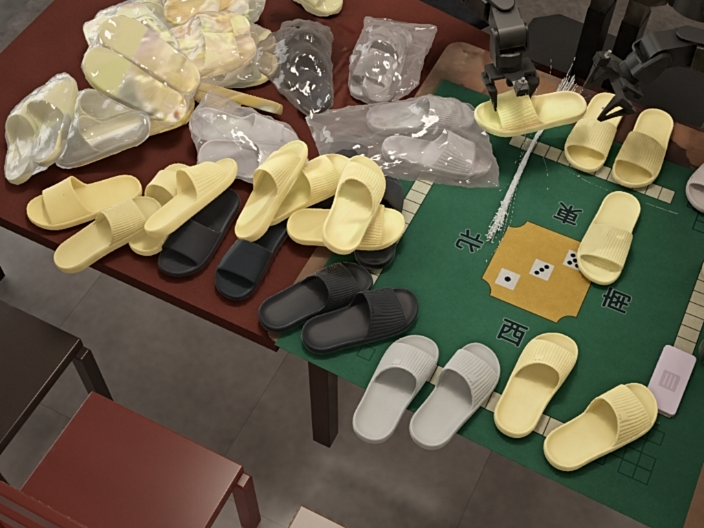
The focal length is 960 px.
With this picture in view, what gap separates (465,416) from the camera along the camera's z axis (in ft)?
6.183

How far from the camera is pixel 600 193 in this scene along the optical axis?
87.80 inches

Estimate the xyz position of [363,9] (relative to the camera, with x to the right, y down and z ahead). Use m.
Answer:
(0.031, -0.689, 2.594)

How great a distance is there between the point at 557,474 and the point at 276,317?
65.1 centimetres

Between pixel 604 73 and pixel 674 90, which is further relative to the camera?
pixel 674 90

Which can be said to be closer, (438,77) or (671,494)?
(671,494)

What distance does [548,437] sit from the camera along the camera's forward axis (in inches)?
73.14

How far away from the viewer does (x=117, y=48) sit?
2.203 metres

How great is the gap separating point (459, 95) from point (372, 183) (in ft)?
1.613

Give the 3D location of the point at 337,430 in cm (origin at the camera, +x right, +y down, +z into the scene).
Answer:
(-3.6, 42.7, 245.3)

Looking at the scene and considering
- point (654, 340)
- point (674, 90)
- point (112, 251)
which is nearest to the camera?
point (654, 340)

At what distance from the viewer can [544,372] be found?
194.9 cm

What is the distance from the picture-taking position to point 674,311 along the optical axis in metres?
2.050

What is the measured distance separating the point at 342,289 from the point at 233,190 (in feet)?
1.270

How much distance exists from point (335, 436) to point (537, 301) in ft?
2.273

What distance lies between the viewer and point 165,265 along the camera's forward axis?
6.863ft

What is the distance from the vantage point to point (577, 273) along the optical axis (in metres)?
2.104

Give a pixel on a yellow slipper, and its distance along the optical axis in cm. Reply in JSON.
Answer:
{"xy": [540, 108], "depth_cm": 219.5}
